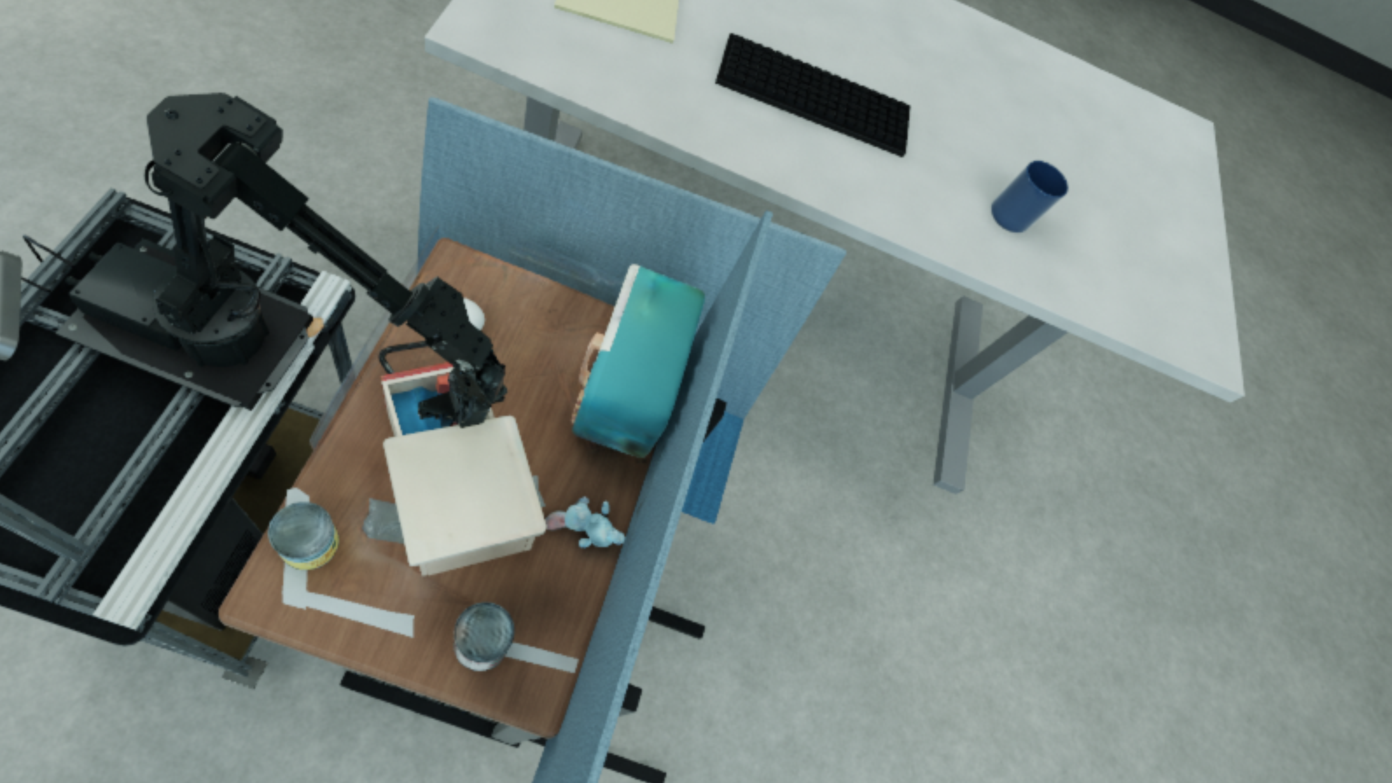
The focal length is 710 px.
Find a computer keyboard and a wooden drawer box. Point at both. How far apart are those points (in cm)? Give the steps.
Computer keyboard: at (829, 100), depth ≈ 125.6 cm
Wooden drawer box: at (490, 500), depth ≈ 79.2 cm
Difference in the image plane ≈ 83.4 cm
Depth difference = 125.6 - 79.2 = 46.4 cm
Straight-line distance = √(difference in the image plane² + depth difference²) = √(83.4² + 46.4²) = 95.4 cm
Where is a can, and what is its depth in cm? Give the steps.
Pixel: (310, 542)
Edge pixels: (287, 505), (319, 567)
Apparent span = √((319 - 287)² + (567 - 505)²) = 70 px
Physical span ≈ 8.0 cm
Distance = focal length × physical span / apparent span = 710 × 8.0 / 70 = 81.1 cm
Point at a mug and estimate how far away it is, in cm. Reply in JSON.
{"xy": [1011, 203], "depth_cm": 121.8}
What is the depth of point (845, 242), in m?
2.170
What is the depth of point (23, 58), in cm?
173.7
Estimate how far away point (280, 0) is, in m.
2.009
